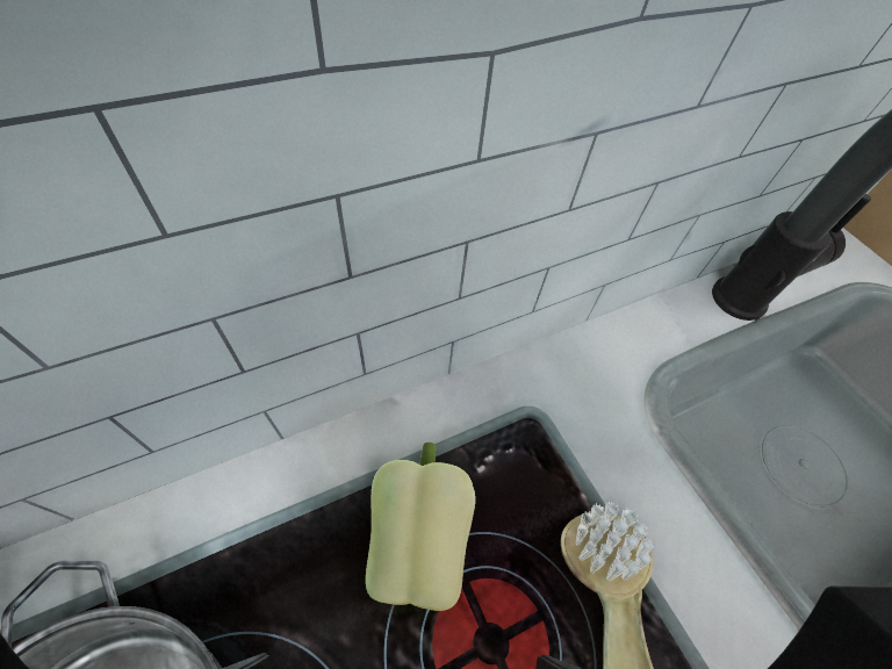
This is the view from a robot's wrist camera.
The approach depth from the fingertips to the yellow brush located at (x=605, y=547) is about 6.5 centimeters.
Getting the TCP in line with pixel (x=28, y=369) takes 11.5 centimeters left and 7.8 centimeters up.
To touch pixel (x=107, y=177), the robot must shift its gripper 6.8 centimeters left, 13.4 centimeters up and 1.7 centimeters forward.
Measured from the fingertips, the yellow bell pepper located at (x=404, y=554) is 5.3 centimeters away.
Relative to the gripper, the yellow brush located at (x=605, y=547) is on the right.
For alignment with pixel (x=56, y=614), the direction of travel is left.
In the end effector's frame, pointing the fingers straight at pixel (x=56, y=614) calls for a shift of 14.9 centimeters left and 3.9 centimeters down.
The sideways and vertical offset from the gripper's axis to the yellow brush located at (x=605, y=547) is 8.3 centimeters right and 1.6 centimeters down.
